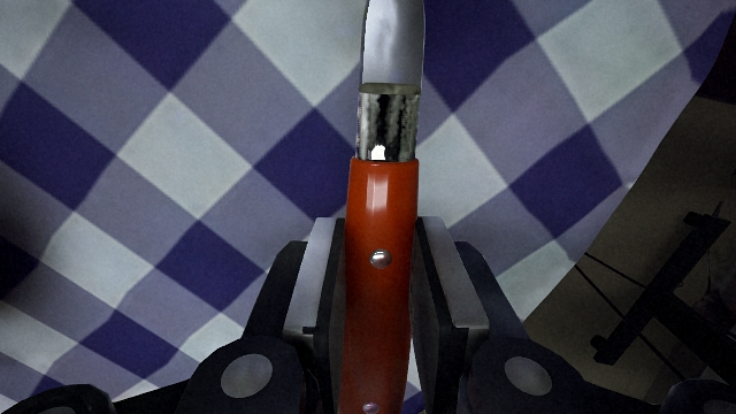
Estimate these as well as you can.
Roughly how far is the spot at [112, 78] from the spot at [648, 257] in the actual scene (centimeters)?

140.0

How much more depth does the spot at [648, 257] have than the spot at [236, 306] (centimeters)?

88.2

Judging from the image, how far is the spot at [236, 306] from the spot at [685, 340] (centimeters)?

123.5

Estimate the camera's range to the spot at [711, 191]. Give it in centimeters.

96.5

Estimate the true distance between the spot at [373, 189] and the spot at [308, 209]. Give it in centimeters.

9.8

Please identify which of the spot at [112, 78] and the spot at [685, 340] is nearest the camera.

spot at [112, 78]

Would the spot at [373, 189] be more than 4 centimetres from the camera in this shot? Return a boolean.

true

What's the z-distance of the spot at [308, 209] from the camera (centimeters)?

15.8

